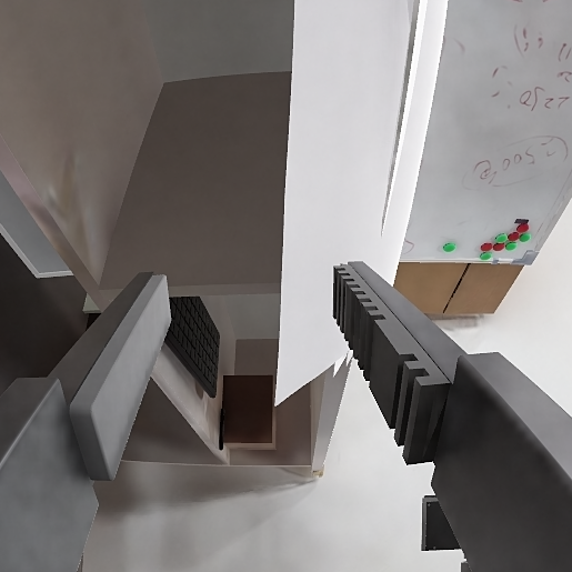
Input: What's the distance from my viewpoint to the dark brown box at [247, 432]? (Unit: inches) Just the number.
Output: 34.6
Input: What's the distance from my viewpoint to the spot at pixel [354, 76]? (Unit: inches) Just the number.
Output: 3.9
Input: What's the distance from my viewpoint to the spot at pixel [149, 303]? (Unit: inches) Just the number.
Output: 3.0
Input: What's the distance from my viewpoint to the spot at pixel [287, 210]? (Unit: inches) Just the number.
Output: 4.5
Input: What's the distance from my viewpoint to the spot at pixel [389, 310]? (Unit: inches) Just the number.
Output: 2.8
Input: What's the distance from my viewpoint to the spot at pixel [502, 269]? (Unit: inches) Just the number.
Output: 39.7
